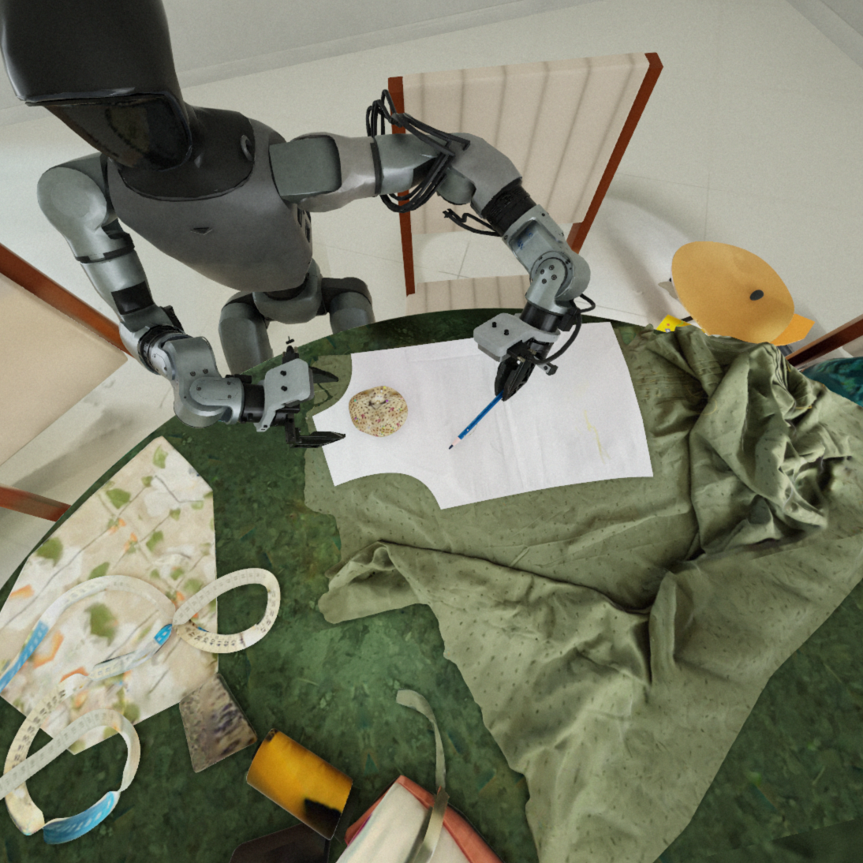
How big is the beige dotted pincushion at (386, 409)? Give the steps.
Actual size ≈ 8.6 cm
Edge pixels: (351, 420), (406, 403)
Size in the image = √((406 − 351)² + (420 − 403)²) = 58 px
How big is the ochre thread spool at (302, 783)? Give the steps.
Actual size ≈ 12.0 cm
Edge pixels: (254, 751), (351, 816)
Size in the image = √((351 − 254)² + (816 − 751)²) = 117 px
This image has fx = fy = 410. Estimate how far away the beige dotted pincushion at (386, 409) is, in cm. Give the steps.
Depth = focal length × actual size ÷ size in the image = 410 × 8.6 ÷ 58 = 60.8 cm
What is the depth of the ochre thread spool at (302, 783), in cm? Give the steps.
Depth = focal length × actual size ÷ size in the image = 410 × 12.0 ÷ 117 = 42.1 cm
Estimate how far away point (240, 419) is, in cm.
50.2
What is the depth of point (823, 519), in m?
0.528
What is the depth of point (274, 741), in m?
0.459
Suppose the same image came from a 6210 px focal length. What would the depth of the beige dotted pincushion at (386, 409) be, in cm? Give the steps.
Depth = focal length × actual size ÷ size in the image = 6210 × 8.6 ÷ 58 = 920.8 cm
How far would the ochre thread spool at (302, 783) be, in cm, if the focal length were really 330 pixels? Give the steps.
Depth = focal length × actual size ÷ size in the image = 330 × 12.0 ÷ 117 = 33.8 cm
